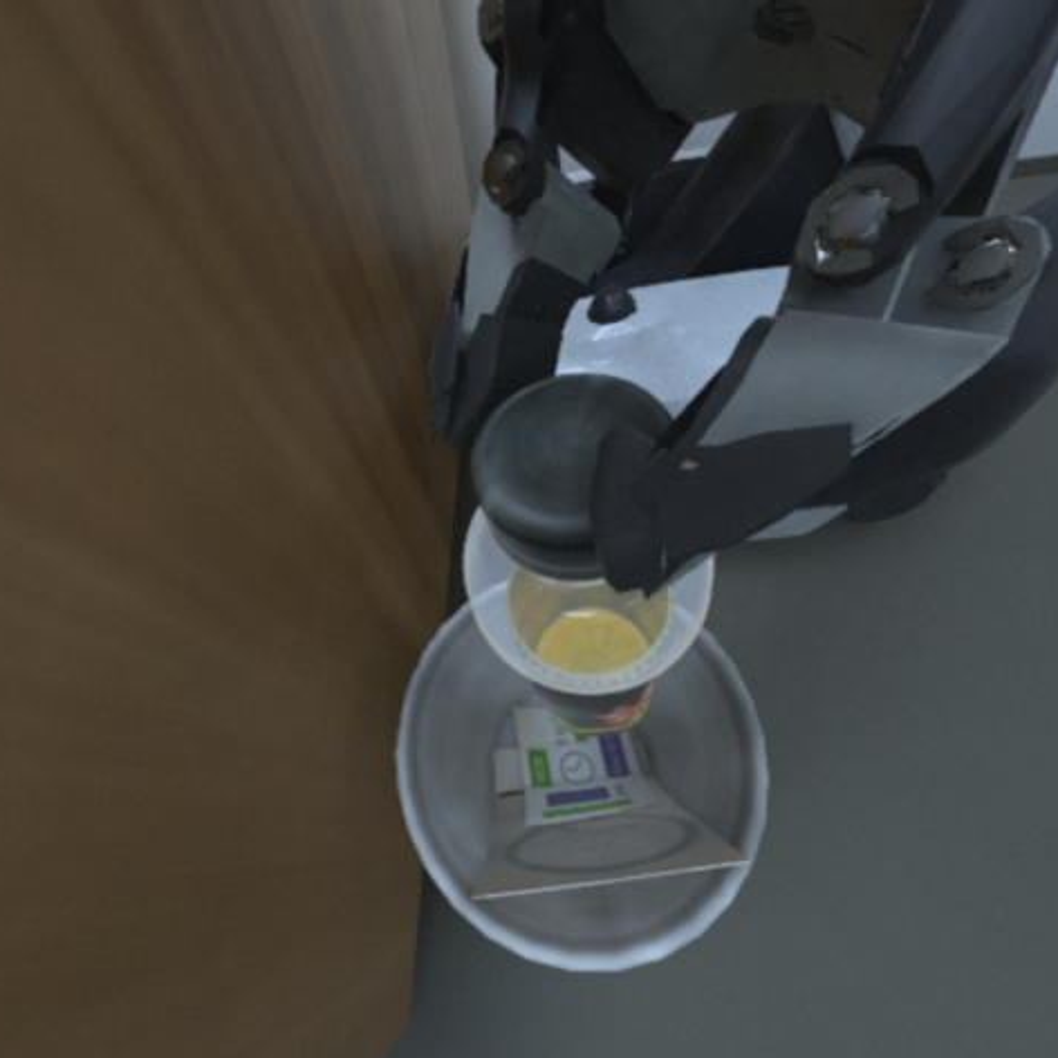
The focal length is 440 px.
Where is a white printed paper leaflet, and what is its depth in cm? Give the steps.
Pixel: (563, 778)
Edges: (522, 767), (636, 755)
Span in pixels = √((636 - 522)² + (767 - 755)²) = 115 px
Actual span ≈ 13.9 cm
Depth = focal length × actual span / span in pixels = 440 × 13.9 / 115 = 53.2 cm
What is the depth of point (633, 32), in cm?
6.6
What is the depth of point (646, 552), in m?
0.06
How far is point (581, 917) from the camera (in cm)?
32.2
